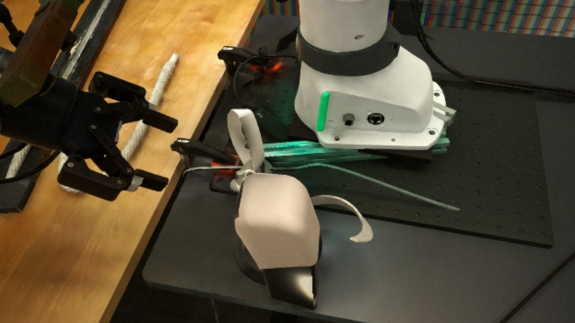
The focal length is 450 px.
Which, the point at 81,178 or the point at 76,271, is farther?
the point at 76,271

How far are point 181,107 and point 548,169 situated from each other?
1.913 feet

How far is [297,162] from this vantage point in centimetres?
64.8

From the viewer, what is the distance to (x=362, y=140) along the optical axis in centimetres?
62.5

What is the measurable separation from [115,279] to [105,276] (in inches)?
0.61

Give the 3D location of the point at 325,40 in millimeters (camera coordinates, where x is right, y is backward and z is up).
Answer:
(46, -538, 147)

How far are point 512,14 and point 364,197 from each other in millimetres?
1084

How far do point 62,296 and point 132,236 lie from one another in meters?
0.112

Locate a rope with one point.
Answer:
(165, 70)

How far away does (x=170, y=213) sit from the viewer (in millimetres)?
626

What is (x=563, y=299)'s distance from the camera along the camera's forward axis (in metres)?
0.516

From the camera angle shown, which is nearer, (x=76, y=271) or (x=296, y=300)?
(x=296, y=300)

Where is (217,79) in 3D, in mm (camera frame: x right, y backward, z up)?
(-129, -814, 150)

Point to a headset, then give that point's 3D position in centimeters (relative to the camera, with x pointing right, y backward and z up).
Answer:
(283, 232), at (-0.4, -37.6, -6.0)

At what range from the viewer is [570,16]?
1.335 meters

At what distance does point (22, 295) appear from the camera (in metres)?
0.578

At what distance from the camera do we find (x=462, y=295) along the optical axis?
0.526 meters

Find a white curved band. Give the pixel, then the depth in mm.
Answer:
[254, 147], 567 mm

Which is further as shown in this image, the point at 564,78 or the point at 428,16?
the point at 428,16

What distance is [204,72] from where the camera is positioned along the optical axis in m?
0.829
